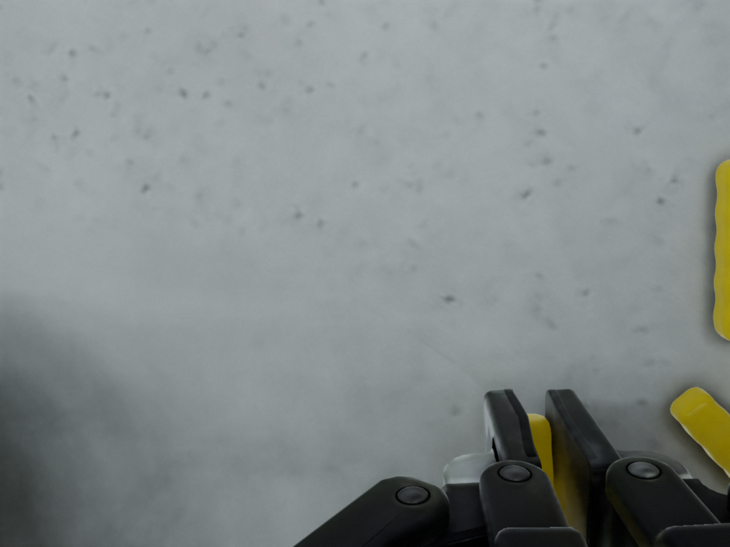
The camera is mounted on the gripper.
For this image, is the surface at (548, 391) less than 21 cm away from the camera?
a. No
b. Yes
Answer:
b
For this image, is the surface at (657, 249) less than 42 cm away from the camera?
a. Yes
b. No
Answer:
a
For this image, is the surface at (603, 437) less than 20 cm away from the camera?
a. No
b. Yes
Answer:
b
